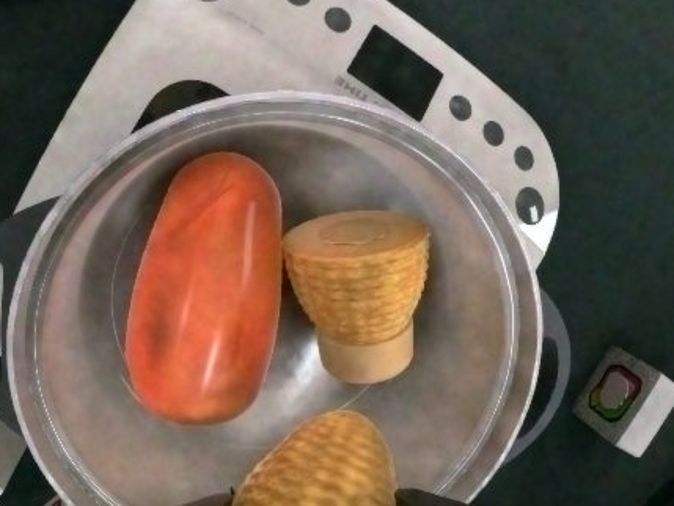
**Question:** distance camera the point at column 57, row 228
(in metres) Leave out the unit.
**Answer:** 0.10

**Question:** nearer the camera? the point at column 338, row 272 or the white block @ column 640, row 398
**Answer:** point at column 338, row 272

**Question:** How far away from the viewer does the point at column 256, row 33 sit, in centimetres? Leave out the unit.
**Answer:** 15

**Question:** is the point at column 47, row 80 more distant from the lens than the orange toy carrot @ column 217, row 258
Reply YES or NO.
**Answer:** YES

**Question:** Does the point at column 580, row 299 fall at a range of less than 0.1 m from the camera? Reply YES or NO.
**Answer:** NO

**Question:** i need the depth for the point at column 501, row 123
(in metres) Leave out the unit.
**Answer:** 0.18

